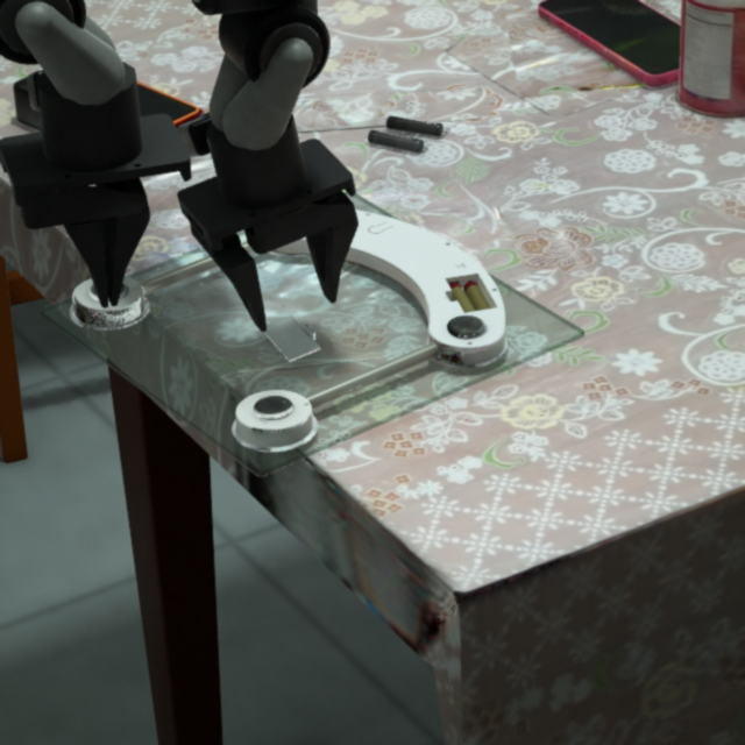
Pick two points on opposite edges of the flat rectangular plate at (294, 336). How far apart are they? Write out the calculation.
True size ≈ 2.8 cm
Opposite edges: (274, 345), (312, 329)
Size in the image = √((312 - 274)² + (345 - 329)²) = 41 px
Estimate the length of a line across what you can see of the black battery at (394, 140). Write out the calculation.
True size ≈ 4.5 cm
Opposite edges: (367, 135), (423, 147)
Size in the image = √((423 - 367)² + (147 - 135)²) = 57 px
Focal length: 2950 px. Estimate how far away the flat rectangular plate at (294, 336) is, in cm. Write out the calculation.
Distance from the camera = focal length · true size / size in the image = 2950 · 2.8 / 41 = 201.5 cm
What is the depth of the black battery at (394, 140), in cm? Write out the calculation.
Distance from the camera = focal length · true size / size in the image = 2950 · 4.5 / 57 = 232.9 cm
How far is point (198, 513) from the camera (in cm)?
259.8
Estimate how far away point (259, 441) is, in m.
1.858
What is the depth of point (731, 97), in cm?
222.8
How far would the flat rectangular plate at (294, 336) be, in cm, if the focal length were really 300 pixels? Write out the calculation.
Distance from the camera = focal length · true size / size in the image = 300 · 2.8 / 41 = 20.5 cm
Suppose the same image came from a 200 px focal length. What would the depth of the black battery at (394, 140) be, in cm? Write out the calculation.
Distance from the camera = focal length · true size / size in the image = 200 · 4.5 / 57 = 15.8 cm
